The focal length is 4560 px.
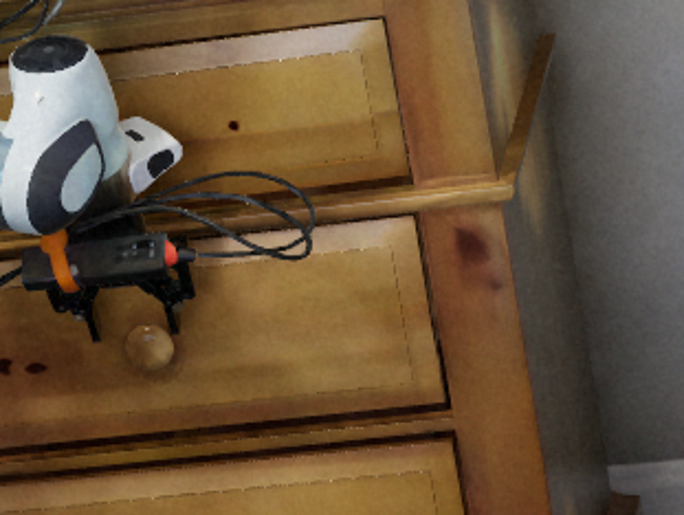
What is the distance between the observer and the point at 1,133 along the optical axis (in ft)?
13.210

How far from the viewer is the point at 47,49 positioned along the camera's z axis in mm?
4051

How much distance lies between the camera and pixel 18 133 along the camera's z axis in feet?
13.169

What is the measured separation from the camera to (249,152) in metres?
4.247

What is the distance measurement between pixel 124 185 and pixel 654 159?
2.529 ft

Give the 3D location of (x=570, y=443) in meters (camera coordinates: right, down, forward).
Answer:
(0.228, 0.185, 4.537)

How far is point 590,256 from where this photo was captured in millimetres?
4742

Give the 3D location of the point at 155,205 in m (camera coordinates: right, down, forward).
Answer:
(-0.169, -0.047, 4.113)

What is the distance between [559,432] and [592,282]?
0.323m

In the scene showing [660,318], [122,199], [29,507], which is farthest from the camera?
[660,318]

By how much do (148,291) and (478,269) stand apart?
31.1 cm

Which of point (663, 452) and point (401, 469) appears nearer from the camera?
point (401, 469)

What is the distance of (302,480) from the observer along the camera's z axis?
4359 mm

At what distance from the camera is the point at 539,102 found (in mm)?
4586

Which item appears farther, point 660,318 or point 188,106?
point 660,318

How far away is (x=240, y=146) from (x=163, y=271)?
0.205m

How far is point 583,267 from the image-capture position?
4.748m

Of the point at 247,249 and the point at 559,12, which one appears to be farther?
the point at 559,12

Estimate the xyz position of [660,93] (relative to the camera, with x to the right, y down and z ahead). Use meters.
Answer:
(0.327, -0.168, 4.668)

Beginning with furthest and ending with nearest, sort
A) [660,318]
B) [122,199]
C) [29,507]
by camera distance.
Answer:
[660,318], [29,507], [122,199]

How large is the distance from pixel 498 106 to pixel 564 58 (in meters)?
0.386

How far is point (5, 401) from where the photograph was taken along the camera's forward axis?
4.358 m

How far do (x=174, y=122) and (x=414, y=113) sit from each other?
0.224 m
